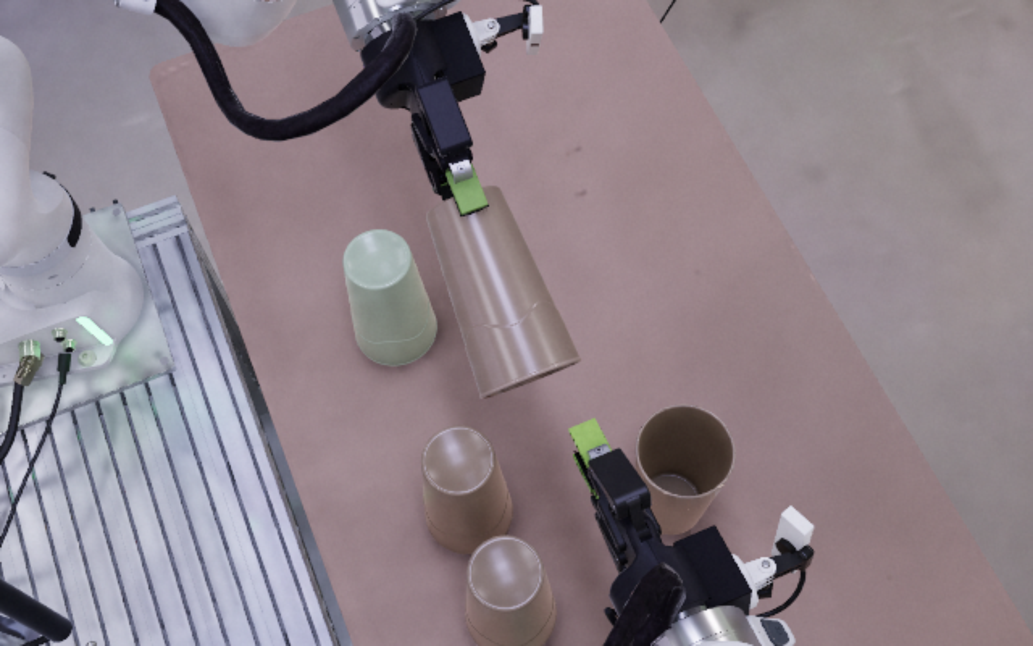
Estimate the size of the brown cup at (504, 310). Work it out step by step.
Actual size: about 14.5 cm
Edges: (469, 215), (532, 382)
Apparent size = sqrt((532 - 469)^2 + (382 - 215)^2) = 178 px
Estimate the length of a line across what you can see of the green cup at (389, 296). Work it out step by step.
Actual size: about 8.0 cm
Edges: (350, 310), (422, 285)
Apparent size = sqrt((422 - 350)^2 + (310 - 285)^2) = 76 px
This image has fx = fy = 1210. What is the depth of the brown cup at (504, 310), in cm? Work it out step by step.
Distance from the camera = focal length * actual size / apparent size = 1210 * 14.5 / 178 = 98.6 cm
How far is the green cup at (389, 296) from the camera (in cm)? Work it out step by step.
Distance from the camera = focal length * actual size / apparent size = 1210 * 8.0 / 76 = 127.4 cm
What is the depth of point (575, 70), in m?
1.46
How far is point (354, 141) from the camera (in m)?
1.42
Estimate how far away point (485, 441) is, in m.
1.08
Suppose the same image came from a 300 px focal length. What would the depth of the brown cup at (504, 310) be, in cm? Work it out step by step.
Distance from the camera = focal length * actual size / apparent size = 300 * 14.5 / 178 = 24.4 cm
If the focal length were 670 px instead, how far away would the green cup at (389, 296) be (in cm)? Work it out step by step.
Distance from the camera = focal length * actual size / apparent size = 670 * 8.0 / 76 = 70.5 cm
